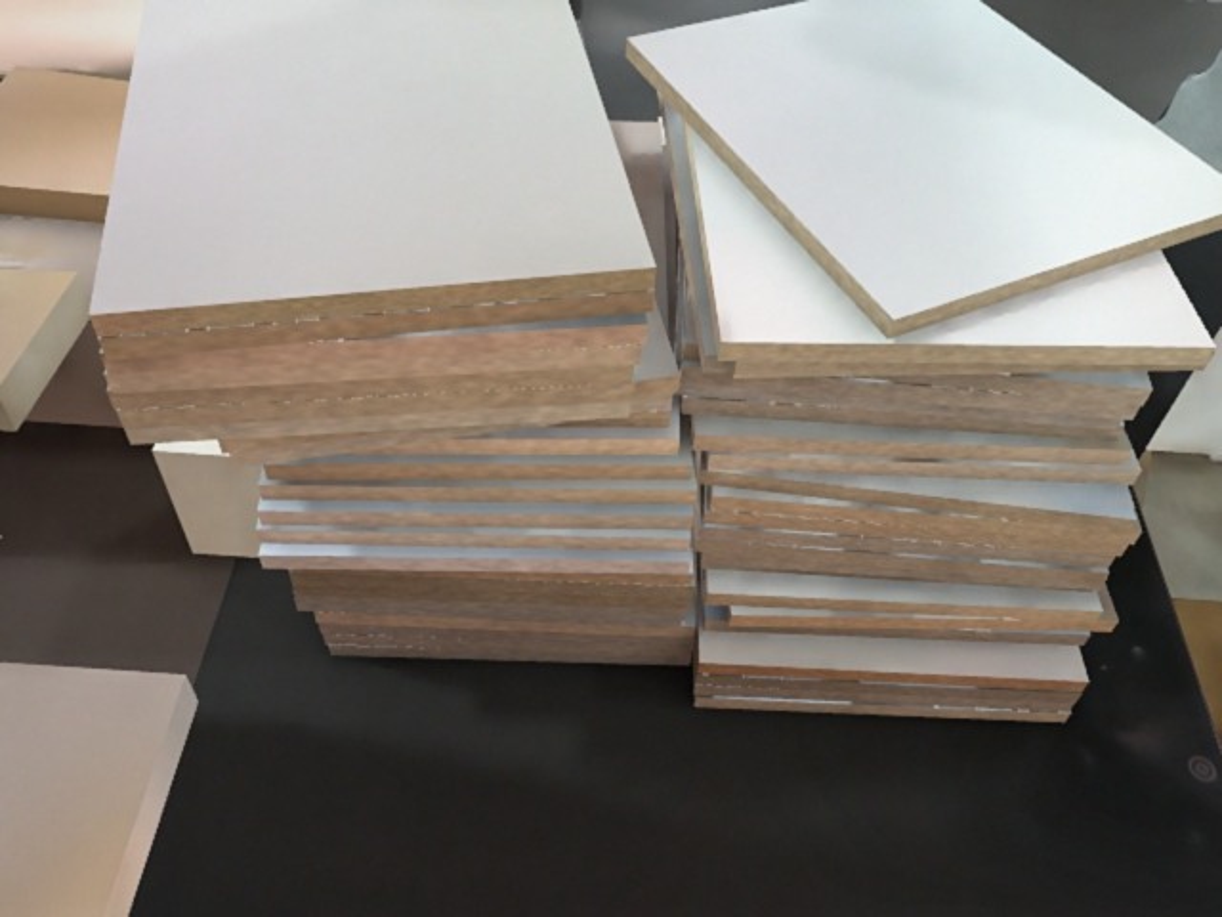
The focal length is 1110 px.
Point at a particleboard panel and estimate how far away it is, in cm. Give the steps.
Location: (392, 407)
Endpoints: (120, 421), (633, 390)
Size in pixels = sqrt((633 - 120)^2 + (421 - 390)^2) = 514 px
Actual size ≈ 23.6 cm
Depth = focal length * actual size / size in pixels = 1110 * 23.6 / 514 = 51.0 cm
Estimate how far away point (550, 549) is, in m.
0.615
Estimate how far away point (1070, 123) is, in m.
0.632
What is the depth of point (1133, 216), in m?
0.576
